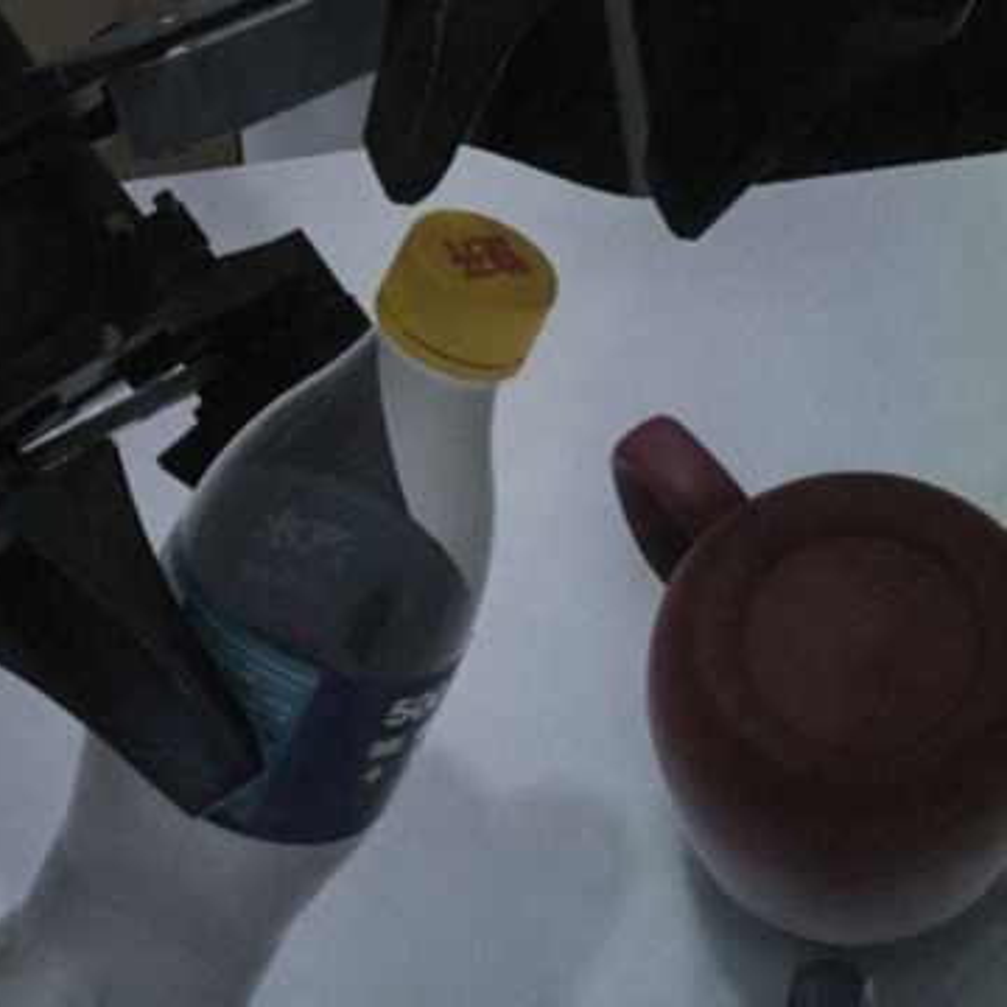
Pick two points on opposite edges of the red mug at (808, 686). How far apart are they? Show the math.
Real size: about 10.8 cm
Edges: (808, 475), (808, 937)
Size in the image = 937 - 475 = 462 px
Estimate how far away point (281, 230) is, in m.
1.171
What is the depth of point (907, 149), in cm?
152.5
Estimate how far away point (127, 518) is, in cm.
89.9
